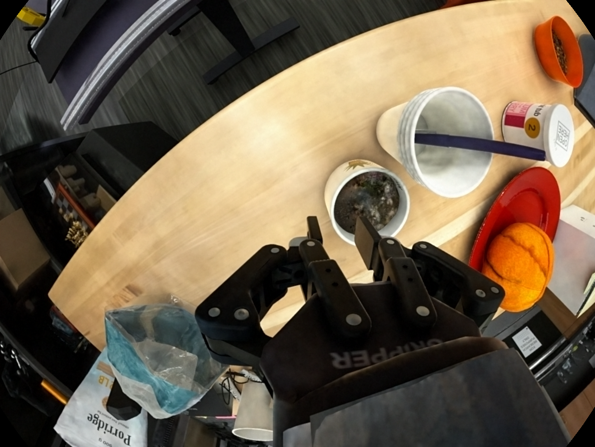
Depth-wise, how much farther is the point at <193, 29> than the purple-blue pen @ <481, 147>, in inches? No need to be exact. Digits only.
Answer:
31
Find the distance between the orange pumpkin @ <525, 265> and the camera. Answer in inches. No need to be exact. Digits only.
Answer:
9
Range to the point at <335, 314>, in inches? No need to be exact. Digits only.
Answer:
3
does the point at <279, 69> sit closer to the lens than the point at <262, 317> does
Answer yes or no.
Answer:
No
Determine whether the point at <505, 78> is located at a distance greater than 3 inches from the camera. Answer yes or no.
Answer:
Yes
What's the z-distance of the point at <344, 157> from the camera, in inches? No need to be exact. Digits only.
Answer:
10
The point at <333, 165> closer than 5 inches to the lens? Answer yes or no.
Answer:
No
